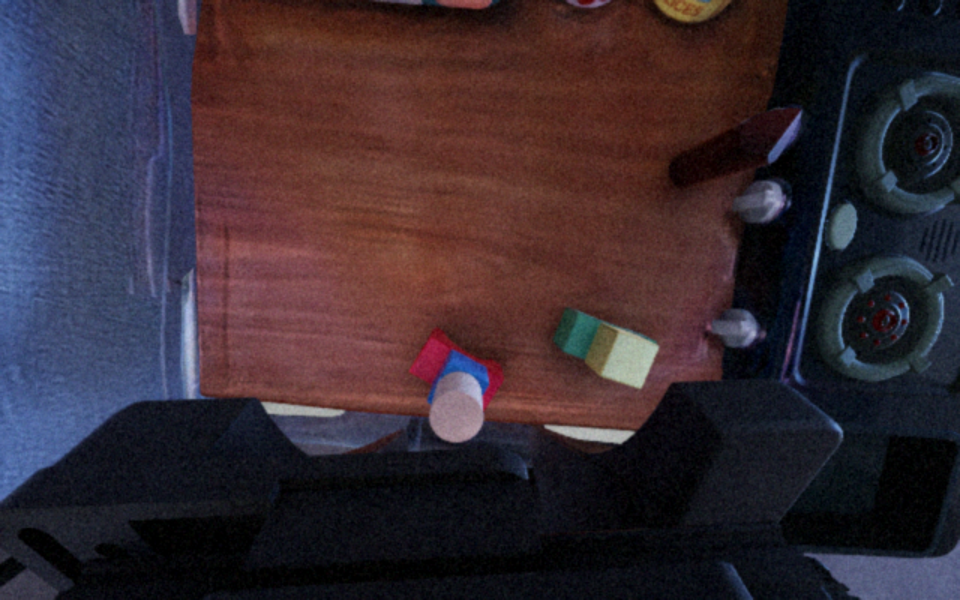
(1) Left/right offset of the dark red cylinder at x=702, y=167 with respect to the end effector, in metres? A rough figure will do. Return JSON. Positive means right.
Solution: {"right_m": 0.16}
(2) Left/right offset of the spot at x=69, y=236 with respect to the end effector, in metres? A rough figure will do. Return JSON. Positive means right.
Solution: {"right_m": -0.34}
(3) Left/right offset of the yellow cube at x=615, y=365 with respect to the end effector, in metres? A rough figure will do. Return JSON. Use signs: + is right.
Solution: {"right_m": 0.09}
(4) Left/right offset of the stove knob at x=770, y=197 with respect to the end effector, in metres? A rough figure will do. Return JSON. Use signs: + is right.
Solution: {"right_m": 0.21}
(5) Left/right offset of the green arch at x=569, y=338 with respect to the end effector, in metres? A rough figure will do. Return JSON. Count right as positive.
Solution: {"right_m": 0.07}
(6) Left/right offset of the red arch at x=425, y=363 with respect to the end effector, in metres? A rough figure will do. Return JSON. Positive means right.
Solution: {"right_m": -0.03}
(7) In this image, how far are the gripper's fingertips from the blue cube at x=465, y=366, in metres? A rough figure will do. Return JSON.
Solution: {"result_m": 0.06}
